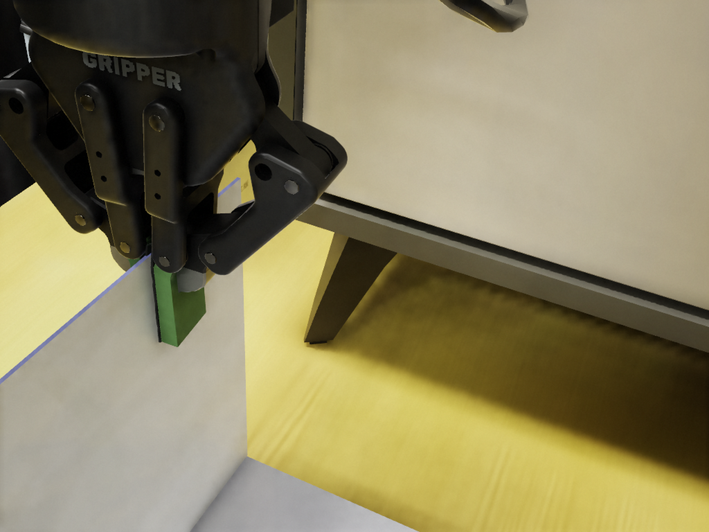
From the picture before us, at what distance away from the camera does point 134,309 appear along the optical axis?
0.290 meters

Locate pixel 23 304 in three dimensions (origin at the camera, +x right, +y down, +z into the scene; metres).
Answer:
(-0.237, 0.027, 0.573)

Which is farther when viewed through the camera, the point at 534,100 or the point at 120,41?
the point at 534,100

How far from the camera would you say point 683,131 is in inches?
14.21

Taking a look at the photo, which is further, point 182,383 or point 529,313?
point 529,313

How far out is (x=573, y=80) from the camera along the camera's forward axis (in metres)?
0.369

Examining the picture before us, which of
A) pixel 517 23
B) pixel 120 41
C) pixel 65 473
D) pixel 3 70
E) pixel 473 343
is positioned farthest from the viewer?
pixel 3 70

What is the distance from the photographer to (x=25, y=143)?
276mm

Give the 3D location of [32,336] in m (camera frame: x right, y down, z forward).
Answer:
(-0.220, 0.048, 0.548)

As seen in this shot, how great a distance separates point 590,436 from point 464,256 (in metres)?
0.162

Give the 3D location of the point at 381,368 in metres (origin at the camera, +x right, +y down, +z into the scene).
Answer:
(0.018, 0.070, 0.549)

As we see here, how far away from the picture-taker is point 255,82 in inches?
9.33

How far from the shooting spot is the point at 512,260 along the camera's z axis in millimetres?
437

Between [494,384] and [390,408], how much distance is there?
0.248 feet

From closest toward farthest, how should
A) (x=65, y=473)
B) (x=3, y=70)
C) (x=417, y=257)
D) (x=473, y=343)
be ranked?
(x=65, y=473) < (x=417, y=257) < (x=473, y=343) < (x=3, y=70)

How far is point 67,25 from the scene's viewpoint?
0.211 m

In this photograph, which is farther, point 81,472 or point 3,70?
point 3,70

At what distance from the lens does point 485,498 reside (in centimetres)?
47.1

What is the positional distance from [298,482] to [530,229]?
18.2 centimetres

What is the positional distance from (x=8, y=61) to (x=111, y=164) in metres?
0.703

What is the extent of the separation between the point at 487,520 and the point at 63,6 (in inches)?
14.26

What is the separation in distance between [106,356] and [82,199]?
56mm

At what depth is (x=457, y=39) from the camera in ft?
1.250
